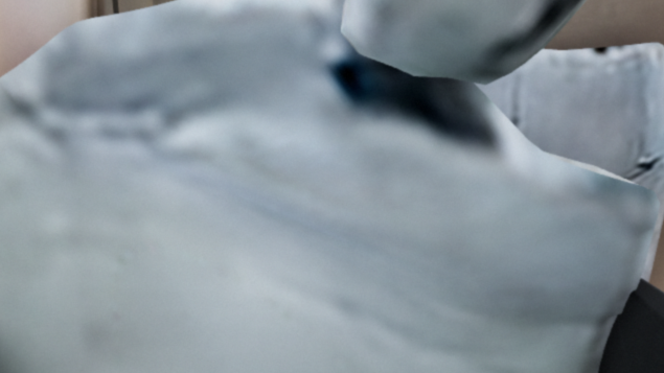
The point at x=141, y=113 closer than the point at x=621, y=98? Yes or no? yes
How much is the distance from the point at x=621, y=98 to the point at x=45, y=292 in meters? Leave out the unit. 0.142
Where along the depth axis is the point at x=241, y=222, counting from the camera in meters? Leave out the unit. 0.082
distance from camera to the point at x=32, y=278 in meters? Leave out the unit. 0.084
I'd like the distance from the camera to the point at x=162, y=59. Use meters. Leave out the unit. 0.072
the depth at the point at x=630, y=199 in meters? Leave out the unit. 0.076
